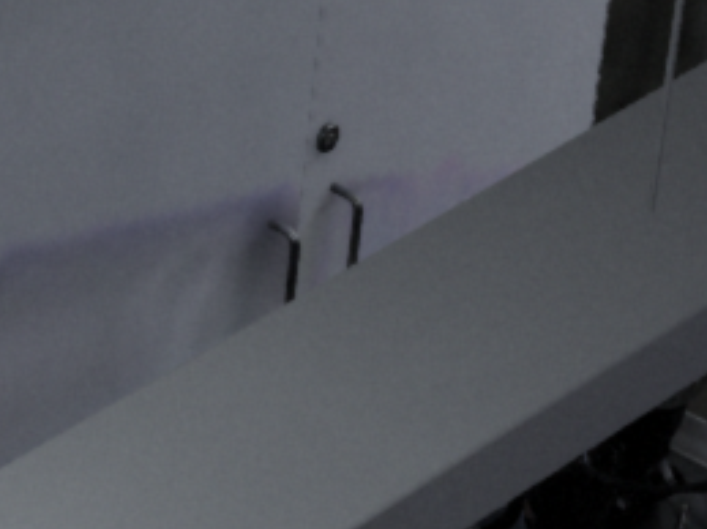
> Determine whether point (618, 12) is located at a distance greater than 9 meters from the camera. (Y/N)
N
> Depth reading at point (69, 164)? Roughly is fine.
Along the camera's viewing axis, point (69, 164) is 4.1 meters out.
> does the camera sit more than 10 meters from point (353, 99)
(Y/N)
N
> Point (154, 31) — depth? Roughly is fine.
The image puts point (154, 31) at a depth of 4.1 meters.
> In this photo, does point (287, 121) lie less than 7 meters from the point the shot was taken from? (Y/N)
Y
